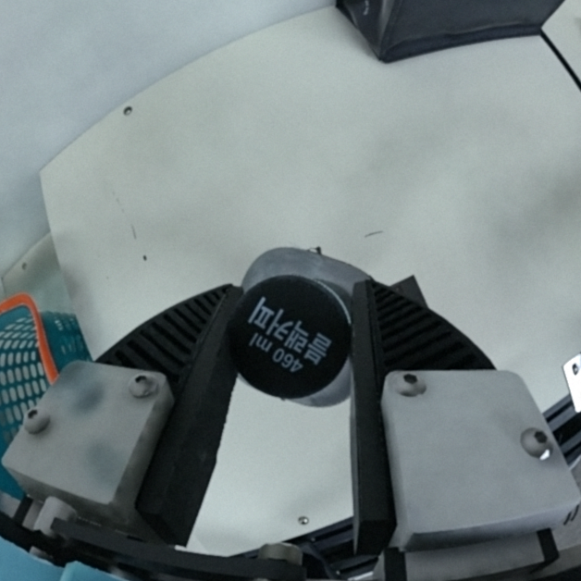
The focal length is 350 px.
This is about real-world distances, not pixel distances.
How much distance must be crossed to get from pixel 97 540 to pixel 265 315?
0.251 feet

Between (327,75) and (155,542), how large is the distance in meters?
0.440

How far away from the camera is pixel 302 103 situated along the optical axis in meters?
0.361

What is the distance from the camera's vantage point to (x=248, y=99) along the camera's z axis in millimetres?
369

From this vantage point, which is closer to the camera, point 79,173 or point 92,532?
point 92,532

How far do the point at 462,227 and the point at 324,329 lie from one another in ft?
0.992

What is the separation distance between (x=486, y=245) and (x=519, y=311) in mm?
84

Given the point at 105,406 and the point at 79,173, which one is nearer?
the point at 105,406

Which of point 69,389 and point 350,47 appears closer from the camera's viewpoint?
point 69,389

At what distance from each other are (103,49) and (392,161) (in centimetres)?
35.8

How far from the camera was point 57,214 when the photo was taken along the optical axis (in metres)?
0.396

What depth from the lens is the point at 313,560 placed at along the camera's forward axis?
32.5 centimetres

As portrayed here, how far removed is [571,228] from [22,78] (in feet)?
2.174

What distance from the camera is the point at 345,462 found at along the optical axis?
0.341 metres

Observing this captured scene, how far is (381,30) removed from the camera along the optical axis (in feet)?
0.995

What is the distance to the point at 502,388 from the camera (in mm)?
58

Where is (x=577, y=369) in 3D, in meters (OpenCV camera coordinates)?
(0.348, 0.094, 0.309)

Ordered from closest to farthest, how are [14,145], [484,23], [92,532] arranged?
[92,532], [484,23], [14,145]

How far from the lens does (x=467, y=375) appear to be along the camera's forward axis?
6.3cm

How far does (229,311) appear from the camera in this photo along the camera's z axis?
111mm

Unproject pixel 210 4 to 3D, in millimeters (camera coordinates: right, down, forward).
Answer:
(-103, -328, 297)

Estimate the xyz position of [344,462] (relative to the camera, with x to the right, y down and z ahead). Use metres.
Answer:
(0.056, 0.187, 0.341)

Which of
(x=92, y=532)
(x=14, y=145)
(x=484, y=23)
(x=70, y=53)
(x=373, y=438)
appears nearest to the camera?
(x=92, y=532)
